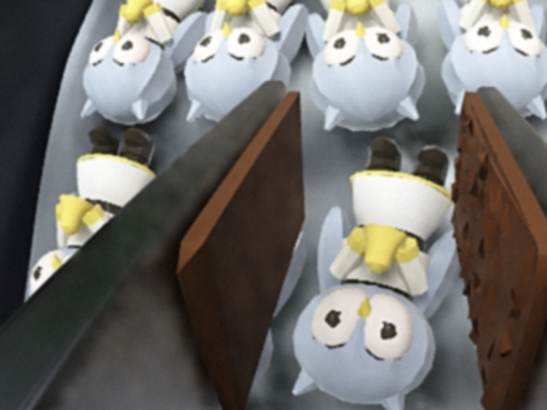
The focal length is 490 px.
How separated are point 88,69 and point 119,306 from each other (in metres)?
0.12

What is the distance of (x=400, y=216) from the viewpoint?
0.340 feet

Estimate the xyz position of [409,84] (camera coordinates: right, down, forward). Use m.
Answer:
(0.032, -0.028, 0.111)

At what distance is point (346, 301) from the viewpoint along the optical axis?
9.3 centimetres

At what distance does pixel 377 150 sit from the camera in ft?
0.37

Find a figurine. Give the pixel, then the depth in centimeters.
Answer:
(378, 351), 8.7 centimeters

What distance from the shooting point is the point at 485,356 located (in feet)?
0.17

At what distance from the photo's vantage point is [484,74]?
10.3 centimetres

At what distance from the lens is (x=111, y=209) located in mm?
125

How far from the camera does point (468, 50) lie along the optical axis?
0.11 meters

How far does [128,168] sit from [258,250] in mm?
79

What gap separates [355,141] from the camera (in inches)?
5.21

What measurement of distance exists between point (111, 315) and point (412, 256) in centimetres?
7.3

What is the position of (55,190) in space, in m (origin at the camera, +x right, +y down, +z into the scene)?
(-0.068, -0.002, 0.143)

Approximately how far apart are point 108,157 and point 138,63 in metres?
0.03
